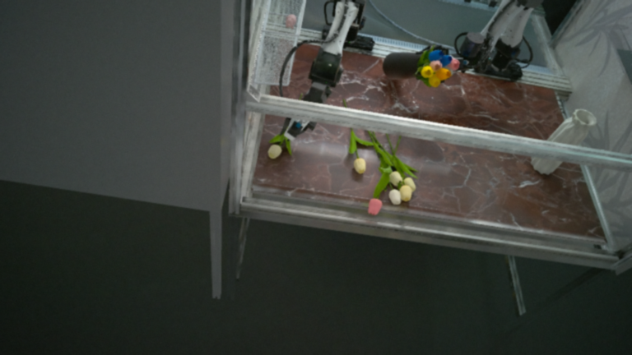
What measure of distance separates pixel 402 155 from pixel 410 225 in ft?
0.808

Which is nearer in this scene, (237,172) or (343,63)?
(237,172)

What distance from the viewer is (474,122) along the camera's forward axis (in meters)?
1.640

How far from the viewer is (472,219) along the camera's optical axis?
4.527 ft

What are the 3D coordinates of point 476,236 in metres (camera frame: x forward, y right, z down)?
(1.371, 0.478, 0.176)

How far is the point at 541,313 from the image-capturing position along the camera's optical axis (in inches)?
70.80

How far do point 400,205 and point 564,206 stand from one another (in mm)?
557

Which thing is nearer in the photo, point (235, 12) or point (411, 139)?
point (235, 12)

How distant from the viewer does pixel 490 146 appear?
1.040 metres

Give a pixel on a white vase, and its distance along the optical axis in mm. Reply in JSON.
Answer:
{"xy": [574, 136], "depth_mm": 1398}

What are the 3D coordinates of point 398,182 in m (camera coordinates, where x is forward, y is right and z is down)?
(1.382, 0.249, 0.014)

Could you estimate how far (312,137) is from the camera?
146.8 centimetres

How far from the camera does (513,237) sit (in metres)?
1.391

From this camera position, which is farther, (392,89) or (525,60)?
(525,60)

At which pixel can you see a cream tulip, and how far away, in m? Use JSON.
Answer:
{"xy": [358, 165], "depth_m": 1.391}

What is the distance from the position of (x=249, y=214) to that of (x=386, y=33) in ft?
3.283

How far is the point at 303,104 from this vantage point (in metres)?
0.999

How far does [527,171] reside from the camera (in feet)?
5.049

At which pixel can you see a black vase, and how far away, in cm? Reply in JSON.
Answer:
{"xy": [401, 70], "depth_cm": 154.7}

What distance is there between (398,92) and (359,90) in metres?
0.149
